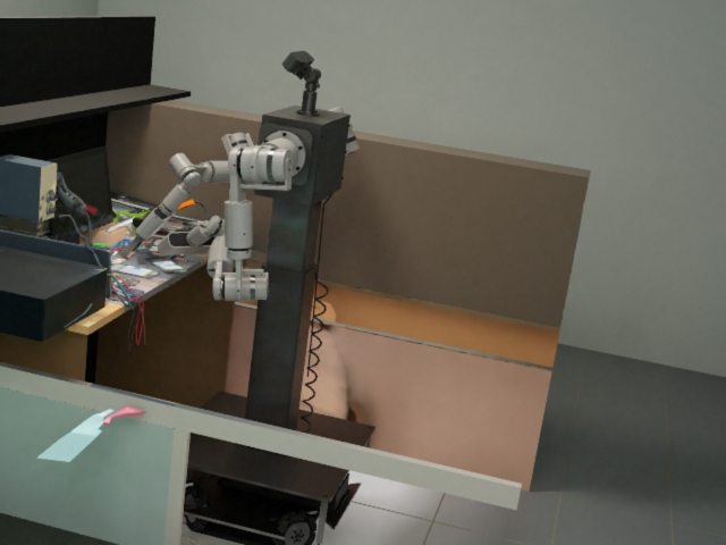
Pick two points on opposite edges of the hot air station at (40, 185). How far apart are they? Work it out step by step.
Real size ≈ 17.2 cm
Edges: (40, 160), (40, 221)
Size in the image = 221 − 160 = 61 px
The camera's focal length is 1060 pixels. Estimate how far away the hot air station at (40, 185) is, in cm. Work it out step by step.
Depth = focal length × real size ÷ size in the image = 1060 × 17.2 ÷ 61 = 298.9 cm
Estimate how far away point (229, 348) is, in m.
3.96
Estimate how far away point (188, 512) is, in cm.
316.7
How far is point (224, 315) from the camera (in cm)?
392.1
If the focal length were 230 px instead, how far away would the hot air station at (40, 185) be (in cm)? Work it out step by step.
Depth = focal length × real size ÷ size in the image = 230 × 17.2 ÷ 61 = 64.9 cm
